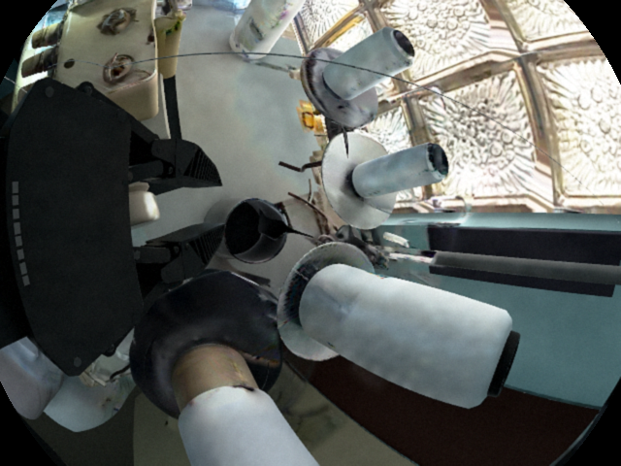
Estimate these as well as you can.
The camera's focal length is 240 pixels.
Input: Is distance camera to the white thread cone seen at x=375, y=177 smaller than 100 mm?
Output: no
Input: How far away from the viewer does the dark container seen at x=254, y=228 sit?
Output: About 335 mm.
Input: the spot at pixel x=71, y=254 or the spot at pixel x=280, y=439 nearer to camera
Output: Should be the spot at pixel x=71, y=254.
